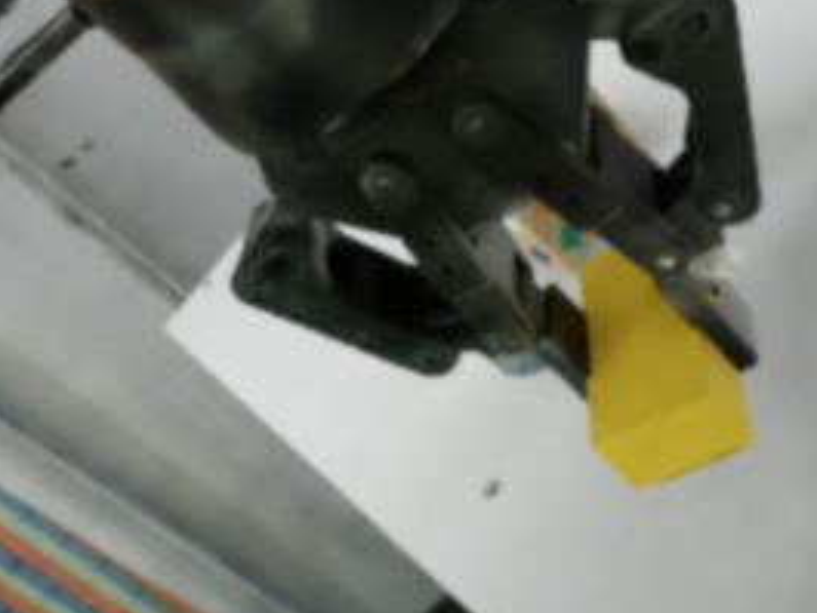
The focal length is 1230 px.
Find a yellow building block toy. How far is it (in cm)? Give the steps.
Position in the image: (639, 340)
Opposite edges: (592, 374), (717, 349)
Apparent span = √((717 - 592)² + (374 - 349)²) = 127 px
Real span ≈ 3.2 cm
Distance = focal length · real span / apparent span = 1230 · 3.2 / 127 = 31.0 cm
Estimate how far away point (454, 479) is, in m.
0.413
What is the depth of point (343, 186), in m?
0.274
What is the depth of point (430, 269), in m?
0.278
